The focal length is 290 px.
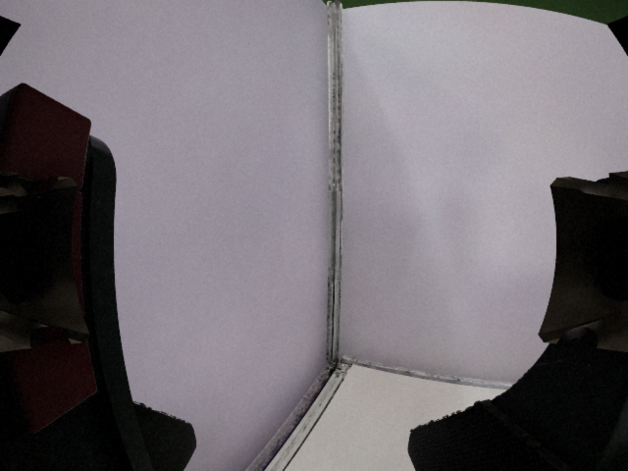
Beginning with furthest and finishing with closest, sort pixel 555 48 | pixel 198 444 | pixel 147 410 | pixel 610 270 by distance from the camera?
pixel 555 48
pixel 198 444
pixel 147 410
pixel 610 270

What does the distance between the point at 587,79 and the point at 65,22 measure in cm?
85.8

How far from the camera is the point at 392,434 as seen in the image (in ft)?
1.579

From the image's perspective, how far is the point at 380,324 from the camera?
71.7cm

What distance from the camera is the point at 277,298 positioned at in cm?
50.5

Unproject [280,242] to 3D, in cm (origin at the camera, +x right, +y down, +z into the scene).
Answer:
(-5.8, 1.3, 49.7)

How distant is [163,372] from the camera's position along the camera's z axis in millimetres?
279

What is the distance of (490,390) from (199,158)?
0.785 m

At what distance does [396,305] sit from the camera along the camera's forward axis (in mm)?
687

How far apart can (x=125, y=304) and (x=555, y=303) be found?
0.306 meters

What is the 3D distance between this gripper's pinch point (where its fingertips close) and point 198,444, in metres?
0.363

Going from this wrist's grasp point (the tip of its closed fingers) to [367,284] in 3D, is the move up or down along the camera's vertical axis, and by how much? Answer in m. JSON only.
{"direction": "down", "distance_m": 0.043}

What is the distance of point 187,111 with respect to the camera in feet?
0.924

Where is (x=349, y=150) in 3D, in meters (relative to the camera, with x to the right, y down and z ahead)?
(0.083, -0.198, 0.652)

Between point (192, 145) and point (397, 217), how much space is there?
47.8cm

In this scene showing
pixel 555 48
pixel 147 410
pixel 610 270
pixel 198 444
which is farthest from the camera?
pixel 555 48

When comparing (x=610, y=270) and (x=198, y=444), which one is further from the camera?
(x=198, y=444)

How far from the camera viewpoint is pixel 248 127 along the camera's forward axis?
1.256ft

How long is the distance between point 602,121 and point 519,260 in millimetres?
389

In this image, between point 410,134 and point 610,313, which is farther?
point 410,134

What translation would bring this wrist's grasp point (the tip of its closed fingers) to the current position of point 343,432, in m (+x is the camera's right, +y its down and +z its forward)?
(0.067, 0.324, 0.400)

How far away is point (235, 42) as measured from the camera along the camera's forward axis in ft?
1.066

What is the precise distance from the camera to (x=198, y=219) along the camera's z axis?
0.322 metres

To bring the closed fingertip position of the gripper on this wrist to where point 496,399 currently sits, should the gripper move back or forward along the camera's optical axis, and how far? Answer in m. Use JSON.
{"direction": "back", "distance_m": 0.045}

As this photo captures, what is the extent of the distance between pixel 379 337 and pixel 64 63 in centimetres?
80.7

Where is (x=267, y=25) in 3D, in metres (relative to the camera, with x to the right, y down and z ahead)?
(-0.075, -0.337, 0.376)

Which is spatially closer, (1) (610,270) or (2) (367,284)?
(1) (610,270)
